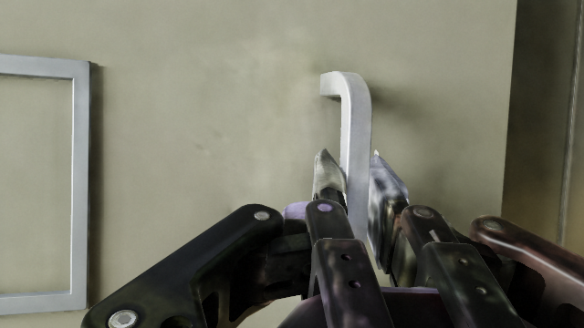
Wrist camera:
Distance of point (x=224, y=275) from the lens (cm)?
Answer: Point (x=224, y=275) sits about 10.5 cm away.
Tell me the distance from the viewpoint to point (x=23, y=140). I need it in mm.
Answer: Close to 152 mm.
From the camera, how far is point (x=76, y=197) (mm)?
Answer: About 156 mm from the camera.
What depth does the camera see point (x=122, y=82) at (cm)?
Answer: I'd say 16.1 cm.
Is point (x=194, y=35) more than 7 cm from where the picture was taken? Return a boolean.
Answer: true
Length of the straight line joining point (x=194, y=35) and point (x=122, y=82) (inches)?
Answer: My estimate is 1.2 in.
